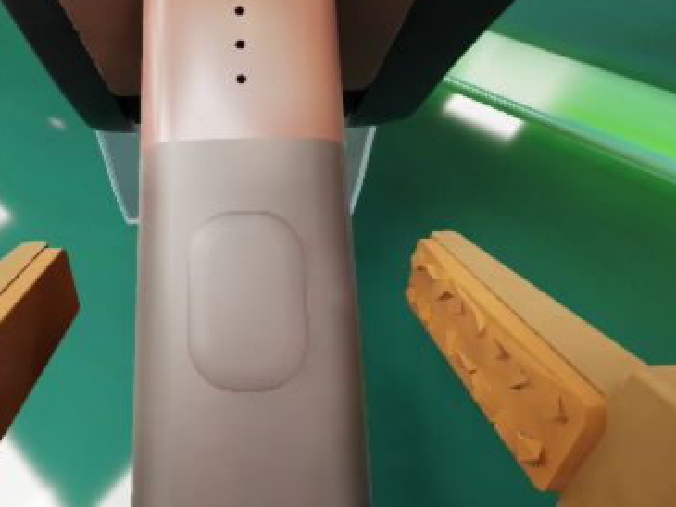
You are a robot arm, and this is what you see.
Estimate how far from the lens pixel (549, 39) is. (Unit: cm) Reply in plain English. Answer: The distance from the camera to pixel (549, 39) is 29 centimetres.
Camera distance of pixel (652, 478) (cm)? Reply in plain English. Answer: Pixel (652, 478) has a depth from the camera of 4 centimetres.
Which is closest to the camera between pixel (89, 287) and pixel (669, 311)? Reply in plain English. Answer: Of pixel (89, 287) and pixel (669, 311), the shallower in depth is pixel (89, 287).
